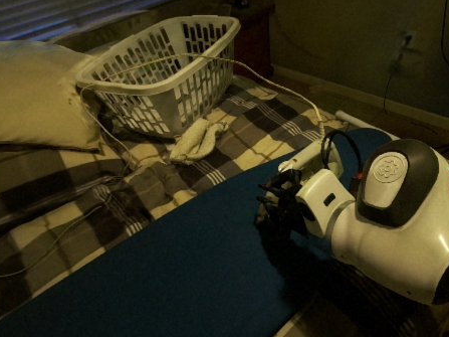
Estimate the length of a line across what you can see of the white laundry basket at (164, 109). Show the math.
True size ≈ 58.7 cm
Edge pixels: (113, 113), (239, 24)
Size in the image = √((239 − 113)² + (113 − 24)²) = 154 px
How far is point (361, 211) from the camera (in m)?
0.33
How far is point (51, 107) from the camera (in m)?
0.78
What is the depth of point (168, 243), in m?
0.60
